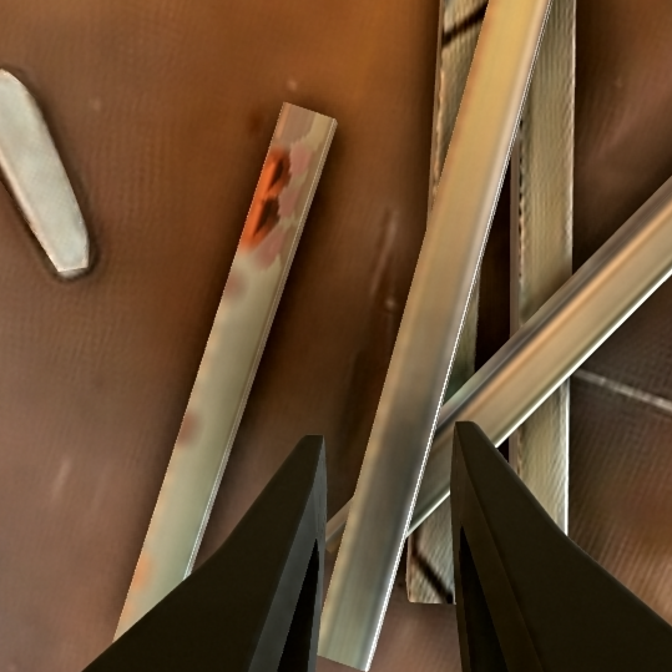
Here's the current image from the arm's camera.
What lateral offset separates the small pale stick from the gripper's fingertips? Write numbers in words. Eighty-seven millimetres to the left.
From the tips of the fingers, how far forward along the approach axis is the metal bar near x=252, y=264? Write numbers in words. Sixty-two millimetres.
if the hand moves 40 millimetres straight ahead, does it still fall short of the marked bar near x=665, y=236 Yes.
